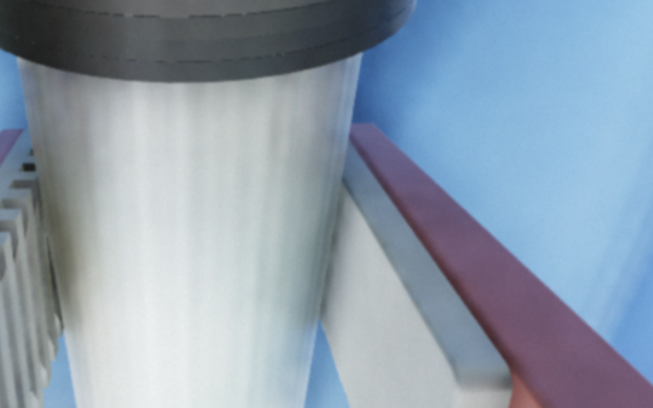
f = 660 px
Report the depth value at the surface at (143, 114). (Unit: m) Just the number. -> 0.043
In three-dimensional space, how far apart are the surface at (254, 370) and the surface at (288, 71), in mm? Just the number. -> 34
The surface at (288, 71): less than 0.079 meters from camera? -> yes
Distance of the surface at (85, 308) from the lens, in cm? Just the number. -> 5.8
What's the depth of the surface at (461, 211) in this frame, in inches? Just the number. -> 2.2
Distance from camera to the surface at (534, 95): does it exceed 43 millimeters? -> yes
